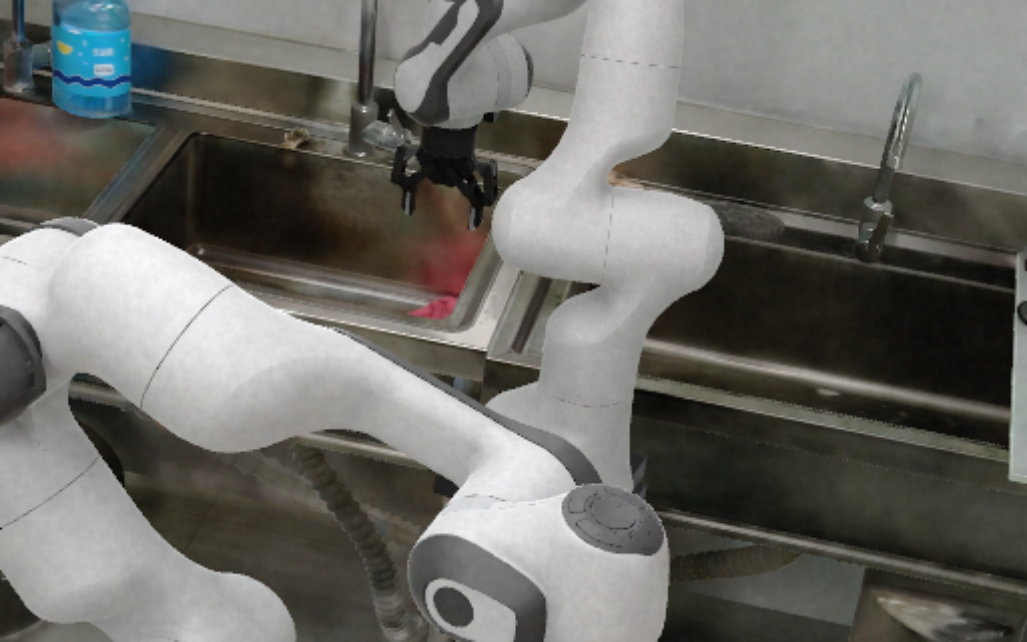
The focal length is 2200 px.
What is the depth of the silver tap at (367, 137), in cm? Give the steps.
True size ≈ 8.3 cm
Opposite edges: (366, 156), (371, 104)
Size in pixels = √((371 − 366)² + (156 − 104)²) = 52 px
Distance from the camera = focal length × true size ÷ size in pixels = 2200 × 8.3 ÷ 52 = 351.2 cm
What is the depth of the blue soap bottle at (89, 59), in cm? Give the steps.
True size ≈ 11.9 cm
Opposite edges: (52, 59), (130, 59)
Size in pixels = 130 − 52 = 78 px
Distance from the camera = focal length × true size ÷ size in pixels = 2200 × 11.9 ÷ 78 = 335.6 cm
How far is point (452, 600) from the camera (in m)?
1.496
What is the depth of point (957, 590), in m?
3.035
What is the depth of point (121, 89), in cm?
336.1
